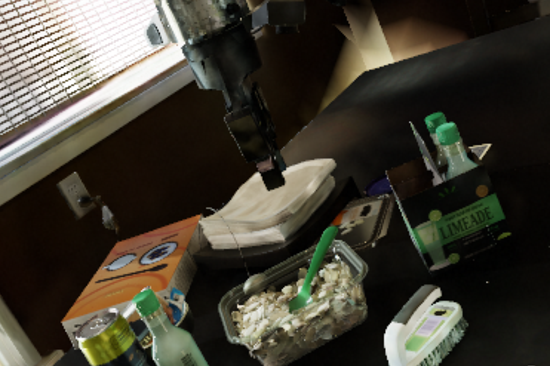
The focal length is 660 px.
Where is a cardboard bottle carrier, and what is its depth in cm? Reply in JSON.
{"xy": [424, 202], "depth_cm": 78.8}
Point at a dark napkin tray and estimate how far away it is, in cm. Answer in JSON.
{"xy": [340, 191], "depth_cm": 111.1}
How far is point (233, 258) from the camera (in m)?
1.06
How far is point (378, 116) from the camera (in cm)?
156.3
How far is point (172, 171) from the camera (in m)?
2.08
